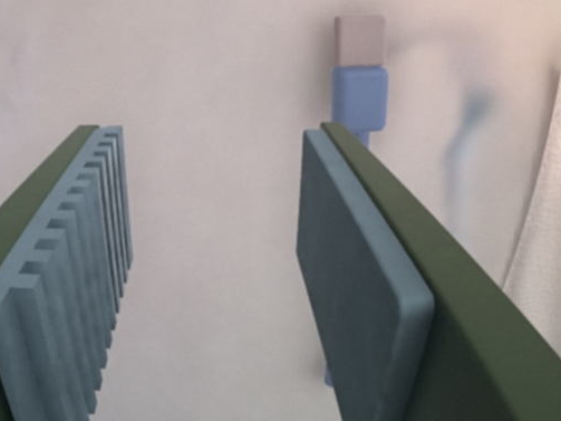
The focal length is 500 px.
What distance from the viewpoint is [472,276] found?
40 mm

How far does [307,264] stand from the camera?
7.7 cm

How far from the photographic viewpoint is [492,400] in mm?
29

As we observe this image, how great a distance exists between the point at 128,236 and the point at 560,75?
0.12m

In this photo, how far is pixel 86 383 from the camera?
5.1 cm

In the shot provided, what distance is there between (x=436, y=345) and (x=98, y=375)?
0.04 meters

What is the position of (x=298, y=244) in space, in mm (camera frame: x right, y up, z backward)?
(3, -6, -85)

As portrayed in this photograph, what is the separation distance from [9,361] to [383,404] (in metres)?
0.03

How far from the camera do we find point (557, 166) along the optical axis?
135mm

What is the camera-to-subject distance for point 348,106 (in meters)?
0.11

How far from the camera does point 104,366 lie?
0.197ft

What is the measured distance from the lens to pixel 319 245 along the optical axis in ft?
0.22

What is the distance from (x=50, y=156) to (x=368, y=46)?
0.08 meters

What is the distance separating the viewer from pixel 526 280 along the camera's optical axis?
152 mm

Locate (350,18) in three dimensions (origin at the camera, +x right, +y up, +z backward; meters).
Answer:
(0.017, 0.042, -0.106)

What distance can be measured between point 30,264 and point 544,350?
0.133ft

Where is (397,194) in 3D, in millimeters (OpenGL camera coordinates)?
(13, 2, -54)

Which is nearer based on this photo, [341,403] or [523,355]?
[523,355]

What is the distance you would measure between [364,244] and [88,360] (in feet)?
0.11
